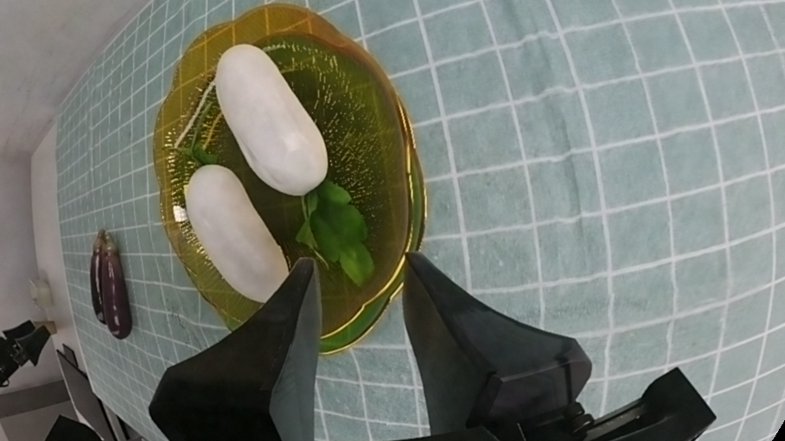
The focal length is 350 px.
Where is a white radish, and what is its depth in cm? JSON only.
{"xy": [288, 158], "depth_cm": 20.7}
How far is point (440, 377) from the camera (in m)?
0.070
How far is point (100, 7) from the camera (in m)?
0.424
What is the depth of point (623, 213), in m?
0.165
